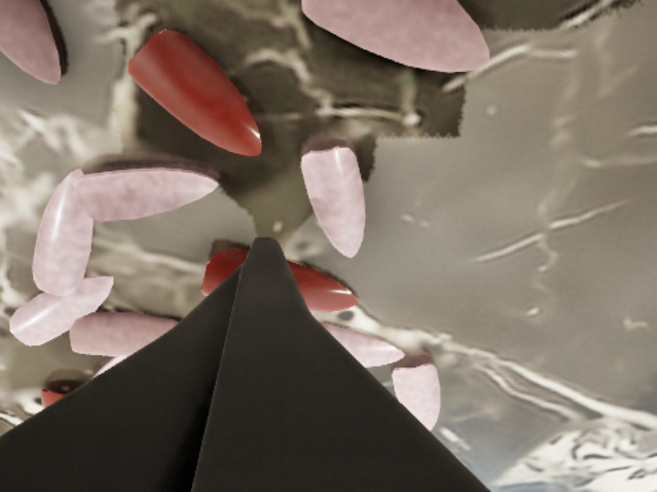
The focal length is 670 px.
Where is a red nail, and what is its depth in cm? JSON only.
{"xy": [223, 123], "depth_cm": 9.4}
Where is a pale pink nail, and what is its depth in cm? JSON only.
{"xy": [325, 167], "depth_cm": 9.7}
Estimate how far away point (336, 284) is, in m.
0.113
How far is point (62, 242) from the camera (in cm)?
10.6
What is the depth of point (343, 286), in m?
0.113
